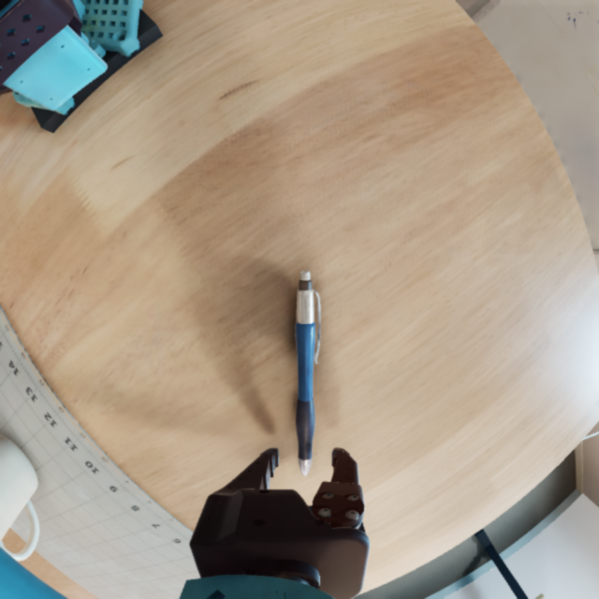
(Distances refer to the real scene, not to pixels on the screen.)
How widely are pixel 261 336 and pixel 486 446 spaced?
211 millimetres

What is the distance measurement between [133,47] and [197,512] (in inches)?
13.26

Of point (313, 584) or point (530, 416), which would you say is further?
point (530, 416)

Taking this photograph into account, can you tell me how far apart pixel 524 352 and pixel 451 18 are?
10.49 inches

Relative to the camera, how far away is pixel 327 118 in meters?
0.158

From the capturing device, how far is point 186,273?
0.169 meters

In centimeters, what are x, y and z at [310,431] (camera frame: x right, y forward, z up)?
(0.7, 17.9, -8.1)

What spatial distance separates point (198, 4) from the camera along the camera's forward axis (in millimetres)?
135

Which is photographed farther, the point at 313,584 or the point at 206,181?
the point at 206,181

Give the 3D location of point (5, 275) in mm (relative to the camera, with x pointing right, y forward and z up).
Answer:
(-219, 157, 18)

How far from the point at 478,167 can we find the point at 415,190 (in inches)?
2.13

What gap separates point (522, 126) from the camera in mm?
165

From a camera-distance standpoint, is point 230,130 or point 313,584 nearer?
point 313,584

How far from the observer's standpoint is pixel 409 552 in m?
0.233

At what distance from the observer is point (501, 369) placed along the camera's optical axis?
0.197m

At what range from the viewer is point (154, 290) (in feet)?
0.555

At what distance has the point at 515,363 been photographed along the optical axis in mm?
198
